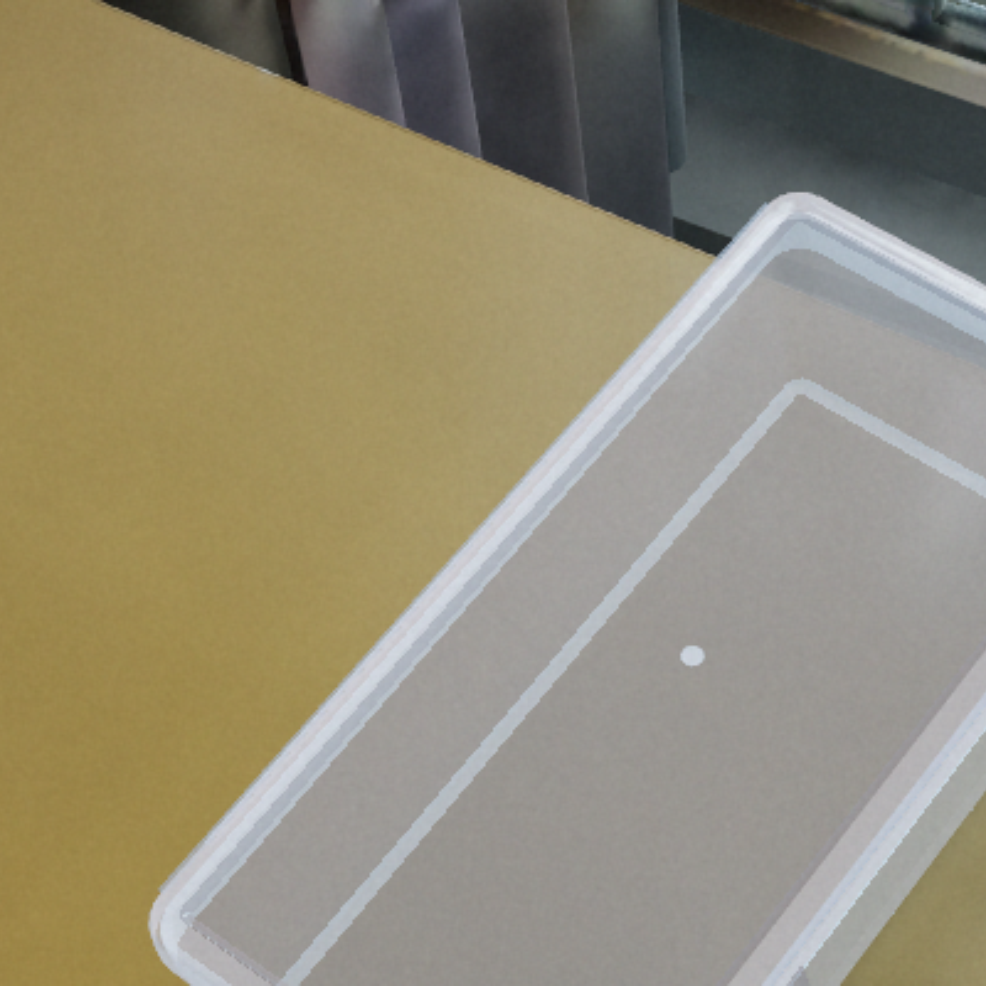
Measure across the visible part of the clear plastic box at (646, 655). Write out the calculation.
Real span ≈ 10.0 cm
Endpoints: (488, 515), (911, 889)
Span in the image = √((911 - 488)² + (889 - 515)²) = 565 px
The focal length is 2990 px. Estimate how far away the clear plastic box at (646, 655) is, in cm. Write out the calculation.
Distance from the camera = focal length · real span / span in the image = 2990 · 10.0 / 565 = 52.9 cm
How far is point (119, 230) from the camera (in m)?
0.646
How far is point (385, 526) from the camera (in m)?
0.600
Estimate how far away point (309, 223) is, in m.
0.644
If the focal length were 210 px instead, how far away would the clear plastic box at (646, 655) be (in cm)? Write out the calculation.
Distance from the camera = focal length · real span / span in the image = 210 · 10.0 / 565 = 3.7 cm
